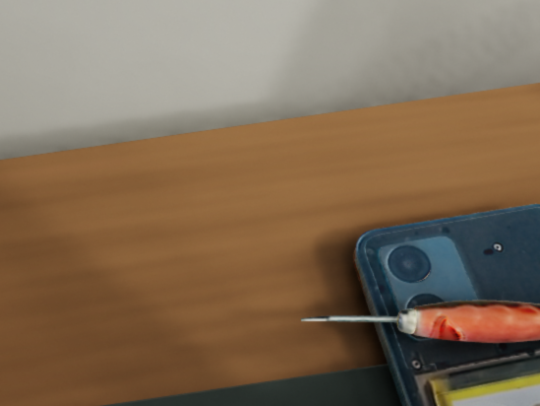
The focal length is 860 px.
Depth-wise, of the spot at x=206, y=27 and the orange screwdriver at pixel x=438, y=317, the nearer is the orange screwdriver at pixel x=438, y=317.
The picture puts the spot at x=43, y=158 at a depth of 29.9 centimetres.
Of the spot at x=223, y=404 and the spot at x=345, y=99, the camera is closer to the spot at x=223, y=404.
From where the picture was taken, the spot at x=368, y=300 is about 26.8 centimetres away.
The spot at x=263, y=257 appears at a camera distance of 28.2 centimetres.
